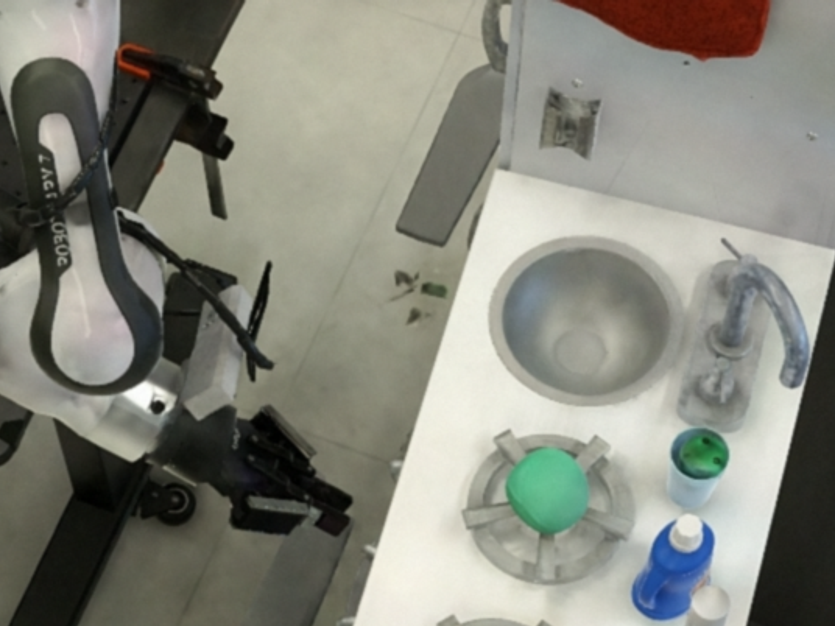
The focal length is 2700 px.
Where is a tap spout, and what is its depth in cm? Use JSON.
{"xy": [790, 366], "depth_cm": 212.3}
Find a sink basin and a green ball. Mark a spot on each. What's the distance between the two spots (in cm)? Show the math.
Sink basin: at (605, 313), depth ≈ 233.7 cm
Green ball: at (542, 499), depth ≈ 214.3 cm
Offset across the image ≈ 18.2 cm
Depth offset = 233.7 − 214.3 = 19.4 cm
Total distance = √(offset across the image² + depth offset²) = √(18.2² + 19.4²) = 26.6 cm
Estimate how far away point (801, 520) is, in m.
2.66
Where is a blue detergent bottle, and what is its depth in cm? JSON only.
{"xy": [675, 581], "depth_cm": 209.6}
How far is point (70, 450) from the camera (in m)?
2.98
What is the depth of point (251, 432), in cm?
222.8
